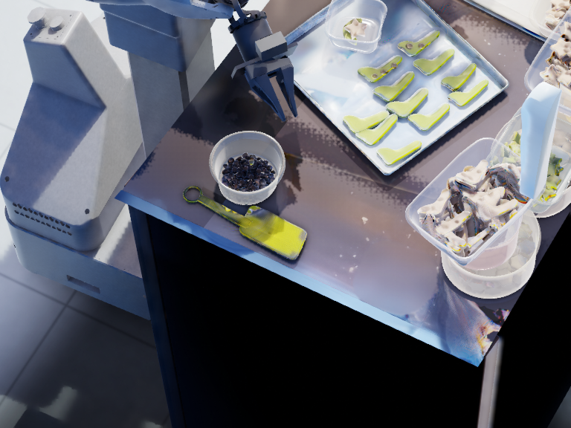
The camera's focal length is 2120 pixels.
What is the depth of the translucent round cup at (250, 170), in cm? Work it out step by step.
Actual span ≈ 11.4 cm
Opposite edges: (232, 133), (265, 199)
Span in pixels = √((265 - 232)² + (199 - 133)²) = 74 px
Distance from the camera = focal length × actual span / span in pixels = 2120 × 11.4 / 74 = 326.6 cm
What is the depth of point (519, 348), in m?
3.47
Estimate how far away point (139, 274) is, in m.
4.25
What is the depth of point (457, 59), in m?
3.41
